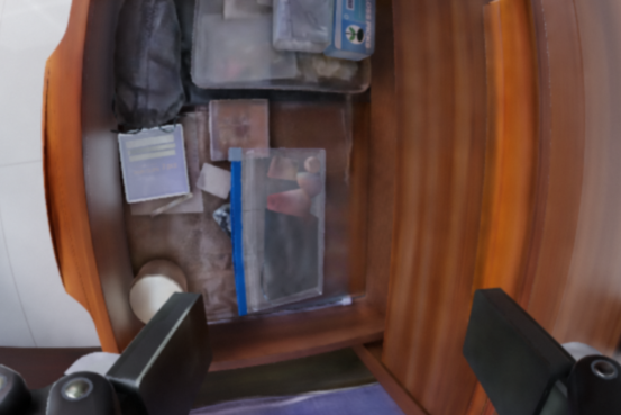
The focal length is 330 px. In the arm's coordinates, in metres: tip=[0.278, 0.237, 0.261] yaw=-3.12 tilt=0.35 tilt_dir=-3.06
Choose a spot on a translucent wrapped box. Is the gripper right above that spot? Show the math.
Translucent wrapped box: pixel (313, 3)
Where the gripper would land: (235, 188)
Offset right in the picture ≈ 0.073 m
Offset up in the picture ≈ 0.193 m
Picture right, in the arm's axes = (cos(yaw), sin(yaw)) = (cos(-3.12), sin(-3.12)) = (-1.000, -0.022)
Picture up, in the arm's axes = (-sin(yaw), cos(yaw)) = (0.022, -1.000)
Move = offset right · picture right + offset up · picture up = 0.073 · (-1.000, -0.022) + 0.193 · (0.022, -1.000) = (-0.069, -0.195) m
New position = tip + move = (0.278, 0.237) + (-0.069, -0.195) = (0.209, 0.042) m
Length of the move = √((-0.069)² + (-0.195)²) = 0.207 m
Lined up (within 0.02 m)? 0.207 ≥ 0.02, so no
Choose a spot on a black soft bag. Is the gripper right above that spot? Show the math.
Black soft bag: pixel (160, 86)
Where the gripper would land: (235, 188)
Offset right in the picture ≈ -0.079 m
Offset up in the picture ≈ 0.112 m
Picture right, in the arm's axes = (cos(yaw), sin(yaw)) = (cos(-3.12), sin(-3.12)) = (-1.000, -0.022)
Picture up, in the arm's axes = (-sin(yaw), cos(yaw)) = (0.022, -1.000)
Move = offset right · picture right + offset up · picture up = -0.079 · (-1.000, -0.022) + 0.112 · (0.022, -1.000) = (0.081, -0.110) m
New position = tip + move = (0.278, 0.237) + (0.081, -0.110) = (0.359, 0.127) m
Length of the move = √(0.081² + (-0.110)²) = 0.137 m
Lined up (within 0.02 m)? 0.137 ≥ 0.02, so no
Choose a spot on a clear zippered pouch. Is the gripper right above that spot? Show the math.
Clear zippered pouch: pixel (261, 213)
Where the gripper would land: (235, 188)
Offset right in the picture ≈ 0.027 m
Offset up in the picture ≈ -0.029 m
Picture right, in the arm's axes = (cos(yaw), sin(yaw)) = (cos(-3.12), sin(-3.12)) = (-1.000, -0.022)
Picture up, in the arm's axes = (-sin(yaw), cos(yaw)) = (0.022, -1.000)
Move = offset right · picture right + offset up · picture up = 0.027 · (-1.000, -0.022) + (-0.029) · (0.022, -1.000) = (-0.028, 0.028) m
New position = tip + move = (0.278, 0.237) + (-0.028, 0.028) = (0.250, 0.265) m
Length of the move = √((-0.028)² + 0.028²) = 0.040 m
Lined up (within 0.02 m)? 0.040 ≥ 0.02, so no
